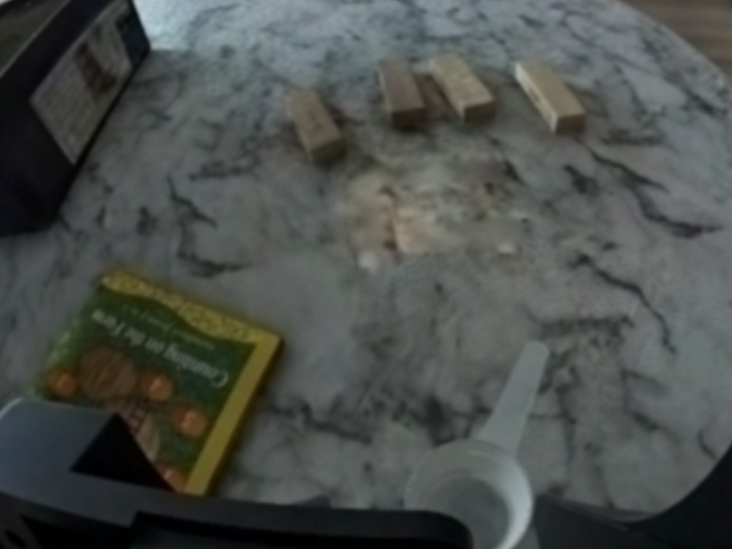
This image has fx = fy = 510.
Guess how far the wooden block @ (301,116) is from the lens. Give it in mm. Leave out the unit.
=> 353
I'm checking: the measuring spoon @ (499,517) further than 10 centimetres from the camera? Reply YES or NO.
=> YES
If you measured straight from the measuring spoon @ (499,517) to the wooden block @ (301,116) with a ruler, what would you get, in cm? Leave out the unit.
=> 28.8
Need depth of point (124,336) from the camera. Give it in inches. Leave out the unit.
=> 10.6
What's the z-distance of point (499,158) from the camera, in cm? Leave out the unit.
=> 32.3
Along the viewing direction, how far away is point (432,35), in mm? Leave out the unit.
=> 427
